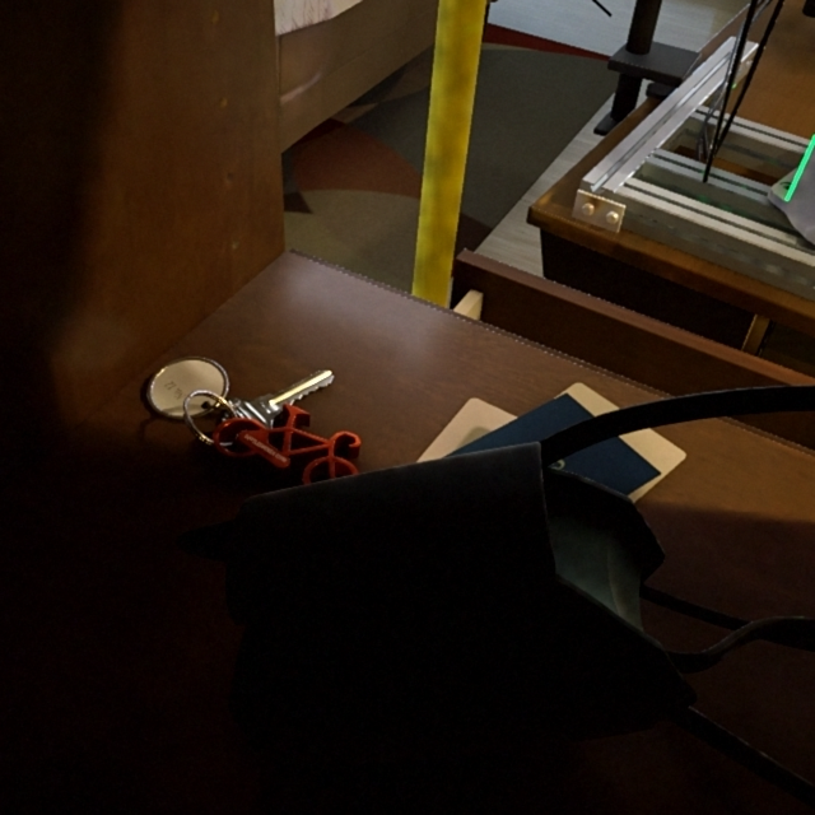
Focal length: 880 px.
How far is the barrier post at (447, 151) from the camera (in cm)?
130.9
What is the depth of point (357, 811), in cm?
23.7
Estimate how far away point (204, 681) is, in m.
0.26
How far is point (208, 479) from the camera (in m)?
0.32
